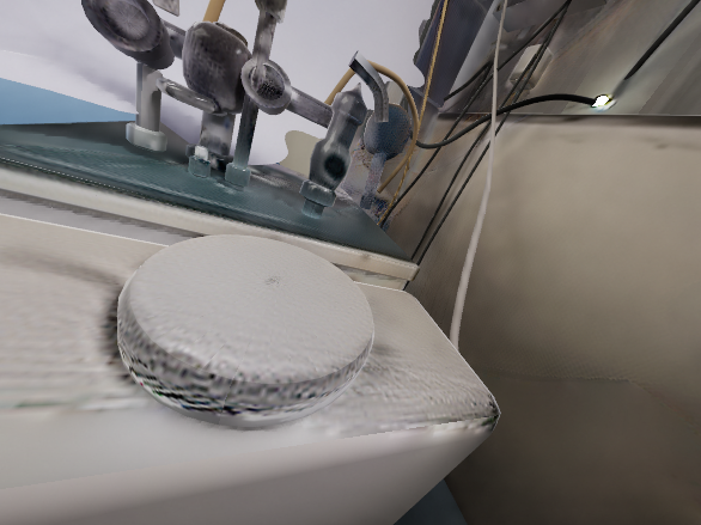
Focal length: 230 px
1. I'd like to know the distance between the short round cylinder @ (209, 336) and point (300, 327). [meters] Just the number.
0.038
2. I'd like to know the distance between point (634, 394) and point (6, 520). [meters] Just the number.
0.746
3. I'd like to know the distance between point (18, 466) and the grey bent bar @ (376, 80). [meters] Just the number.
0.332
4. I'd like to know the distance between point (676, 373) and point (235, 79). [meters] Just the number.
0.785
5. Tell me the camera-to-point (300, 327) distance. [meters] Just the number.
0.117
